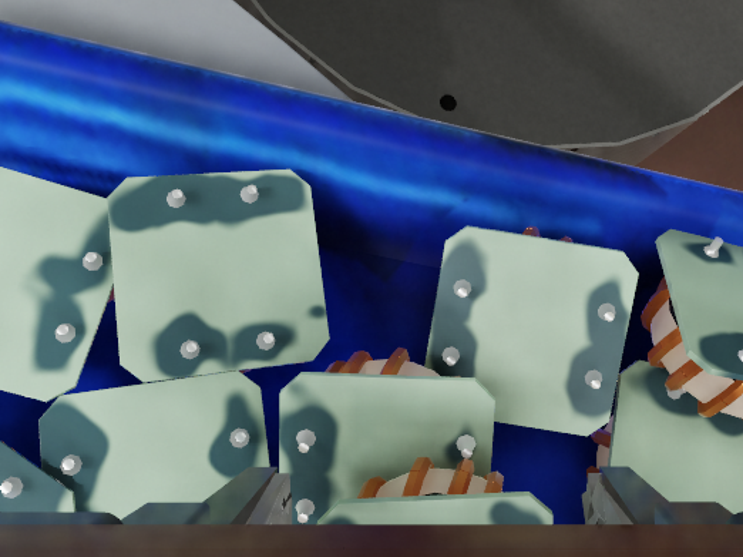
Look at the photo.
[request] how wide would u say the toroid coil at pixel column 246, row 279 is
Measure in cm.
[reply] 3.6
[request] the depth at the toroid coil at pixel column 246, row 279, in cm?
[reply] 17.0
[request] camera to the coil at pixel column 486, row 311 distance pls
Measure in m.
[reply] 0.175
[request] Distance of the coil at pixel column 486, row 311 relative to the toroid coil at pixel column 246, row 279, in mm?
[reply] 44
